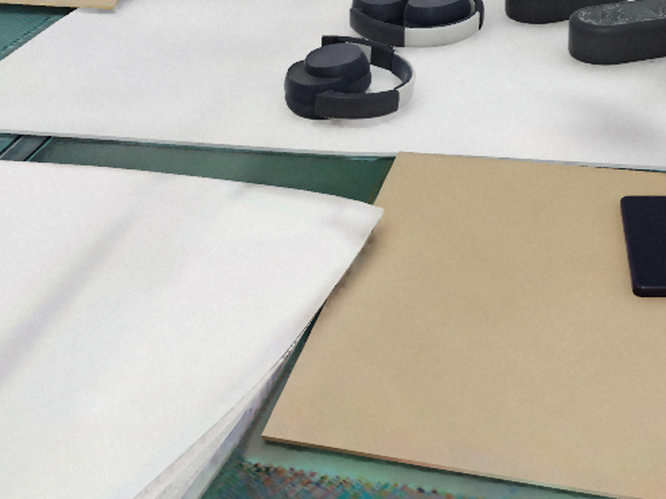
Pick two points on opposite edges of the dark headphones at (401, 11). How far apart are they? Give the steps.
Physical size ~ 16.7 cm
Endpoints: (350, 9), (484, 16)
Size in the image = sqrt((484 - 350)**2 + (16 - 9)**2) = 134 px
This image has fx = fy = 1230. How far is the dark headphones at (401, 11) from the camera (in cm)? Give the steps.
Depth = focal length * physical size / size in the image = 1230 * 16.7 / 134 = 153.3 cm
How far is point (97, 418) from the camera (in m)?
0.864
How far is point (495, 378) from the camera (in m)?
0.926
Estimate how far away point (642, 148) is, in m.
1.256
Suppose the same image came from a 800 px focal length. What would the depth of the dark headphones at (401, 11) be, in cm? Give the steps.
Depth = focal length * physical size / size in the image = 800 * 16.7 / 134 = 99.7 cm
